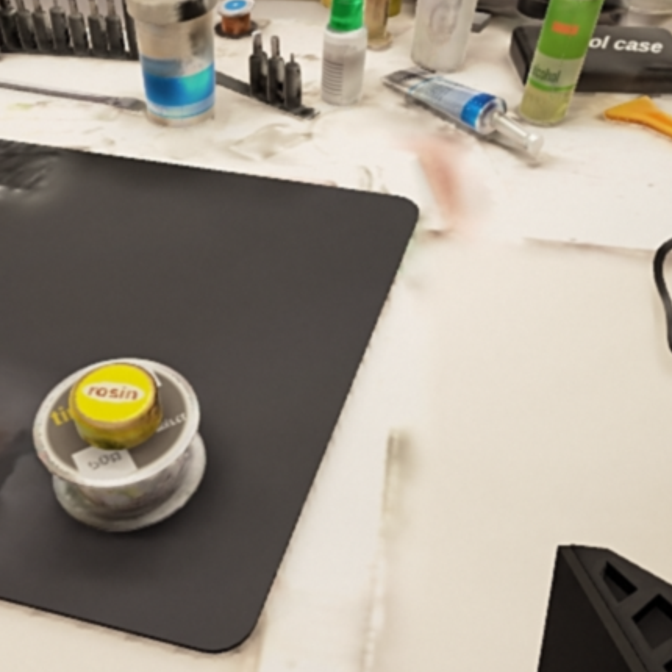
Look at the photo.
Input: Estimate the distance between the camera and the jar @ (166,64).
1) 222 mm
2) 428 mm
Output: 2
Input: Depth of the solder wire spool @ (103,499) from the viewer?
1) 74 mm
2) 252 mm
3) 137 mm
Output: 2
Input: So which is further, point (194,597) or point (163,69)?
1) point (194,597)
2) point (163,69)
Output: 2
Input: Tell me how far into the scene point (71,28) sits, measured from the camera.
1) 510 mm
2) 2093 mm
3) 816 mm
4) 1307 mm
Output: 1
